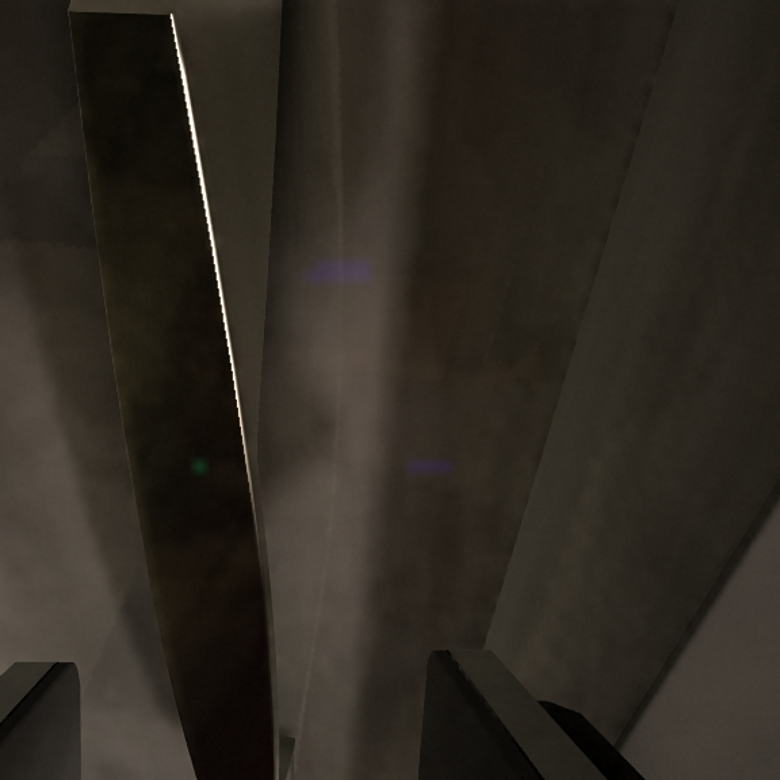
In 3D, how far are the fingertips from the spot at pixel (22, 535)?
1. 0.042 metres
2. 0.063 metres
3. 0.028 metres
2.
